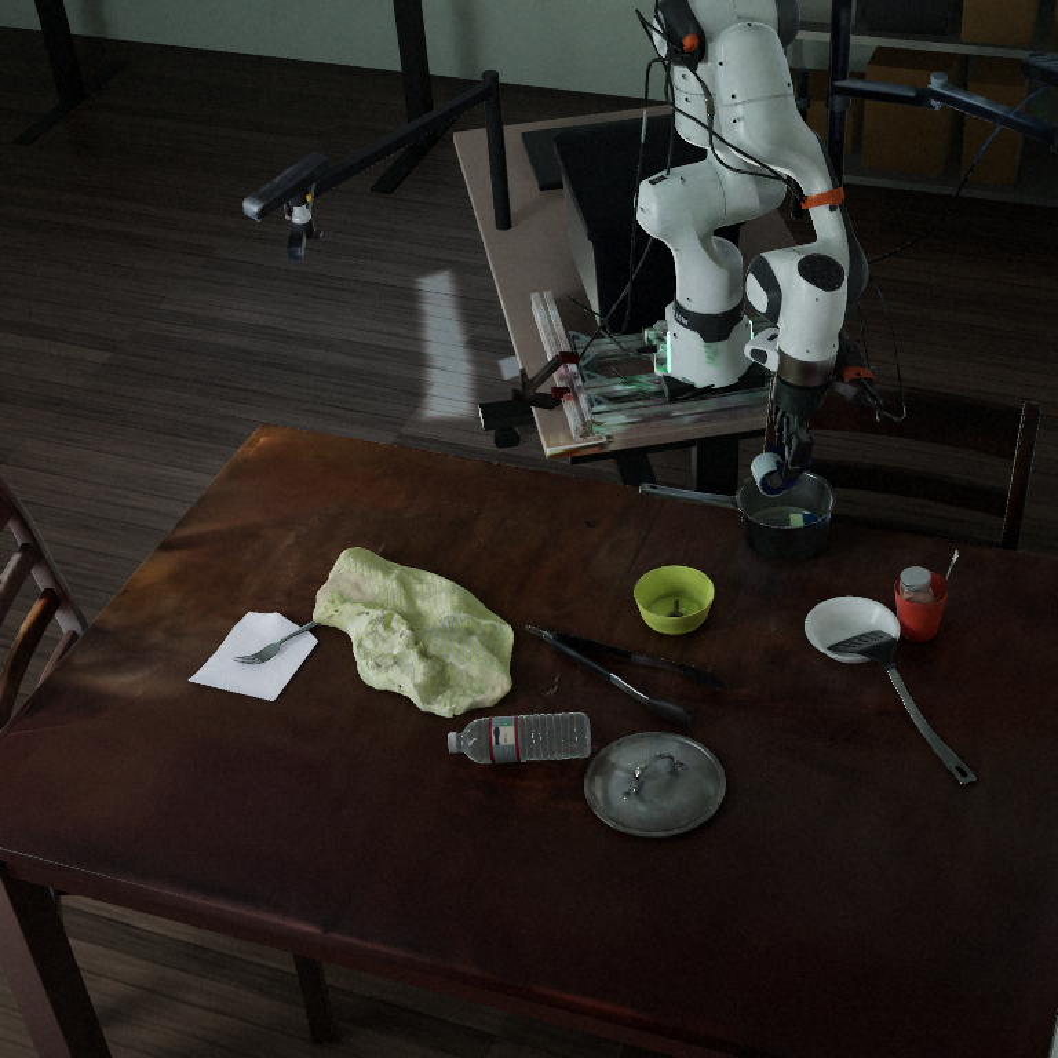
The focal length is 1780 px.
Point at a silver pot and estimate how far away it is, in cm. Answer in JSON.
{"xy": [762, 521], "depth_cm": 285.6}
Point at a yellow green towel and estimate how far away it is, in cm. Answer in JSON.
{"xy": [408, 620], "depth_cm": 272.0}
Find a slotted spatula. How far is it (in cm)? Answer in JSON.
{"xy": [885, 652], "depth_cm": 253.5}
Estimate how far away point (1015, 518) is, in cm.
278.1
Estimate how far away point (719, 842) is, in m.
2.35
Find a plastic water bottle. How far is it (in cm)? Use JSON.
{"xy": [500, 734], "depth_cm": 245.2}
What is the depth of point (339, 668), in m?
2.67
